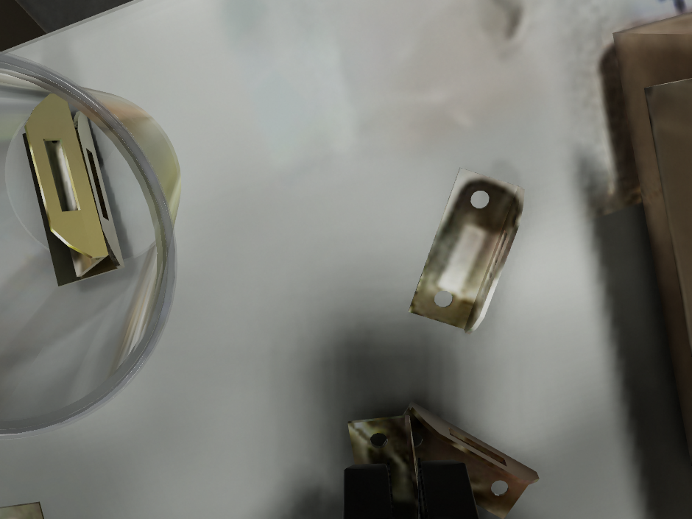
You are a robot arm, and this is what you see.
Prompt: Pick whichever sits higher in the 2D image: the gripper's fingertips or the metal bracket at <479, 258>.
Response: The metal bracket at <479, 258>.

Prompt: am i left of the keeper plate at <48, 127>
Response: Nope.

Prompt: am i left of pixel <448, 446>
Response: Yep.

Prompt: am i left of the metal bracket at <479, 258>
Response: Yep.

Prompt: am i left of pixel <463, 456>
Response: Yep.

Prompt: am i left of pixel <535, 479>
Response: Yep.

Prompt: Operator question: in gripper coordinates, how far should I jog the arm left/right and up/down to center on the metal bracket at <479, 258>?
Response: 24 millimetres right / 13 millimetres up.

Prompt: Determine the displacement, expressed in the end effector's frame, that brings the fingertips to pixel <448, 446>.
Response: 18 millimetres right / 38 millimetres down / 56 millimetres forward.

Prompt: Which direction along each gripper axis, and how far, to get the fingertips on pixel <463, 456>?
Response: 22 millimetres right / 41 millimetres down / 55 millimetres forward.

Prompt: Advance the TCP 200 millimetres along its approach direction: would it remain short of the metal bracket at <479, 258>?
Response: Nope.

